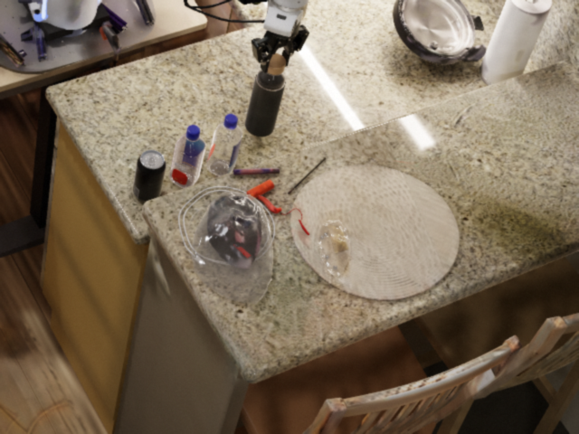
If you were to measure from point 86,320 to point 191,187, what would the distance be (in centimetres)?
76.6

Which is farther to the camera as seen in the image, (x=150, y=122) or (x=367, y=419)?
(x=150, y=122)

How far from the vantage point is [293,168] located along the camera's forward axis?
375.4 cm

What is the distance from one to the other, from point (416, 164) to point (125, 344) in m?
0.865

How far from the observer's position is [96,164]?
3.809 m

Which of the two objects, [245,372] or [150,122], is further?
[150,122]

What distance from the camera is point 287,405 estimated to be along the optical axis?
376.4 centimetres

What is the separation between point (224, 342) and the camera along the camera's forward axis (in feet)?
11.311

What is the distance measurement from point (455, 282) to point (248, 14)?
987 millimetres

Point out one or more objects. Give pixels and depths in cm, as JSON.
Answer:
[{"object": "black can", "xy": [154, 171], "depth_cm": 367.8}, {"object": "clear plastic bag", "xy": [230, 239], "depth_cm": 355.3}, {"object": "round woven placemat", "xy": [384, 219], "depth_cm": 370.4}, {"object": "black bottle", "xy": [266, 83], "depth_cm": 377.2}]

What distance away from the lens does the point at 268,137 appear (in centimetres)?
395.2

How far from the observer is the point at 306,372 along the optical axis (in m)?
3.829

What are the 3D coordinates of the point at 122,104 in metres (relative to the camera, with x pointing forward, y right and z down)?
(3.935, -0.401, -0.271)

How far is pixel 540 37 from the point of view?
4211 millimetres

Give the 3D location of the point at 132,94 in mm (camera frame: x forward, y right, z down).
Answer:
(3959, -379, -296)

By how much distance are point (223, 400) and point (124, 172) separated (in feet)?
1.958

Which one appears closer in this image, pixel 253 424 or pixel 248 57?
pixel 253 424

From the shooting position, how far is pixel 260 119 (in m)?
3.860
